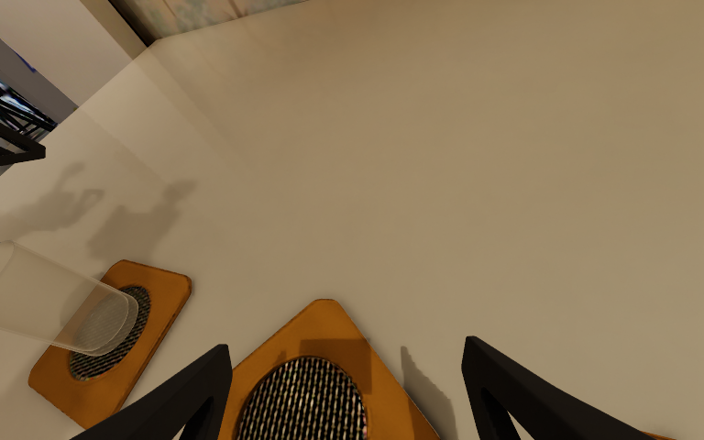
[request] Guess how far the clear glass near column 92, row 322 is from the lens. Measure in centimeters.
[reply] Around 29.0 cm.
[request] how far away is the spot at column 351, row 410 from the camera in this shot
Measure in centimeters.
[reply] Around 21.3 cm.
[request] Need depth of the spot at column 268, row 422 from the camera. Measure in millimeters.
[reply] Around 227 mm.
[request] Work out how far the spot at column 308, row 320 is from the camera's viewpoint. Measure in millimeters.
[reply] Around 259 mm.
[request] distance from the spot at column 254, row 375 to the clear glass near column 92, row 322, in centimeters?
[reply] Around 16.6 cm.
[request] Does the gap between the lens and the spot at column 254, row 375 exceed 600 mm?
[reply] Nope.
